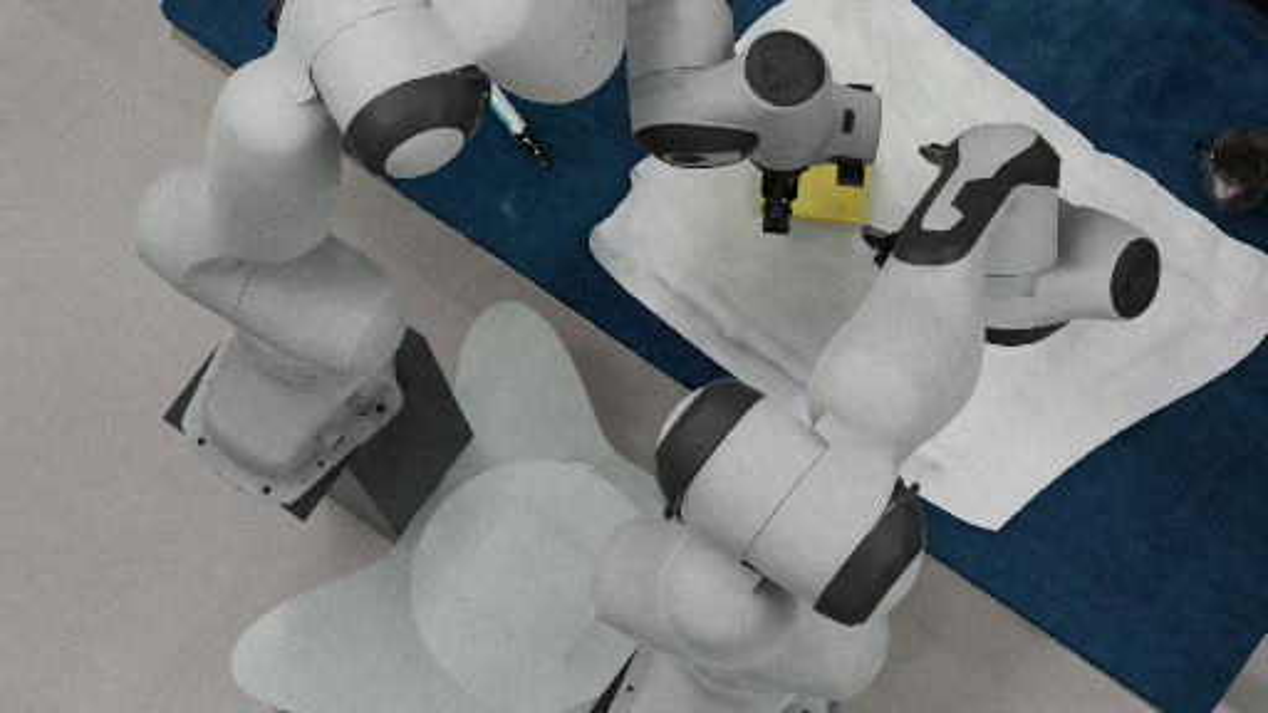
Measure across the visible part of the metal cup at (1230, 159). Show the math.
Actual size ≈ 8.0 cm
Edge pixels: (1230, 128), (1230, 212)
Size in the image = 212 - 128 = 84 px
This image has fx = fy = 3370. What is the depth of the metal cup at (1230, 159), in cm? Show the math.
Distance = focal length · actual size / size in the image = 3370 · 8.0 / 84 = 321.0 cm
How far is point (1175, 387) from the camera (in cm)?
320.4
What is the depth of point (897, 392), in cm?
250.1
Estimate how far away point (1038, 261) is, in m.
2.787
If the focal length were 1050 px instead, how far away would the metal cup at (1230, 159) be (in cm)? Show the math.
Distance = focal length · actual size / size in the image = 1050 · 8.0 / 84 = 100.0 cm
